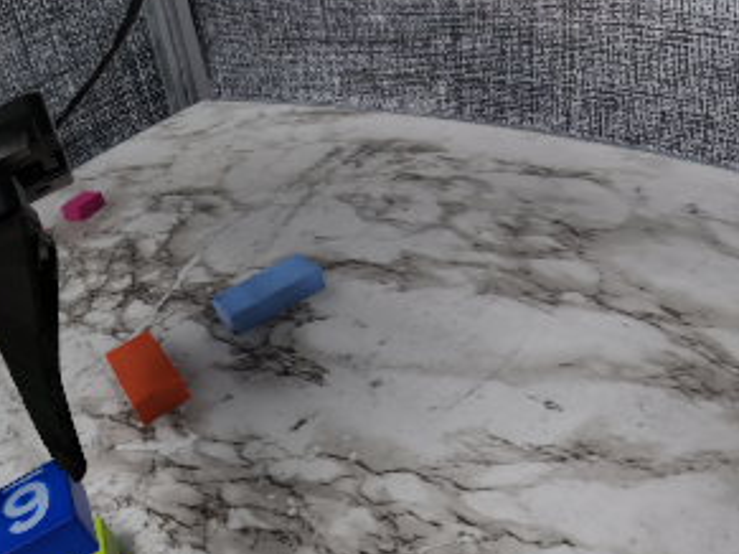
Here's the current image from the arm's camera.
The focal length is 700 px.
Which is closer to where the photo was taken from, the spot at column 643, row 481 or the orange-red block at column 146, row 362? the spot at column 643, row 481
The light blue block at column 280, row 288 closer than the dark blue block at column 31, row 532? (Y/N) N
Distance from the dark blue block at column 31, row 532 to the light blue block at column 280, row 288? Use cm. 24.0 centimeters
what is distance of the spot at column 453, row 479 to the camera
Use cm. 27.0 centimeters
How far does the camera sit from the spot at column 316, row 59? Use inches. 30.3 inches
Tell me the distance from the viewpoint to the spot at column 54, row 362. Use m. 0.205 meters
